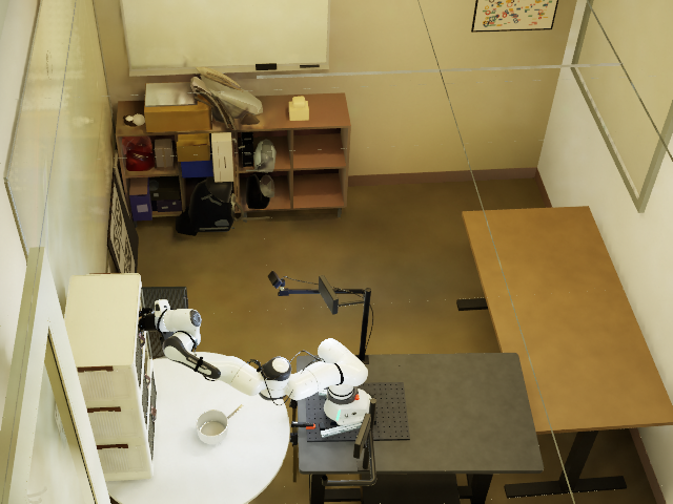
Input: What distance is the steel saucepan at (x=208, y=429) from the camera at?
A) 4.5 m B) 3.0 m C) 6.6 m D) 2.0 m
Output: A
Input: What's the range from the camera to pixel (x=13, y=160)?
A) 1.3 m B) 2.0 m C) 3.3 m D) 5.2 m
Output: C
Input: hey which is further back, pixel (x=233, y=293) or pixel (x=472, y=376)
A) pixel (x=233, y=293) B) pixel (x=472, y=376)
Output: A
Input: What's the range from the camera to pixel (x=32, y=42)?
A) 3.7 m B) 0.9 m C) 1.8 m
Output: A
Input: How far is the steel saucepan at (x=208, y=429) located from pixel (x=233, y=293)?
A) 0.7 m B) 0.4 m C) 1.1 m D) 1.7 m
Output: D
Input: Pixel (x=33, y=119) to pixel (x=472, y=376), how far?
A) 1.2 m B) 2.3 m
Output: B
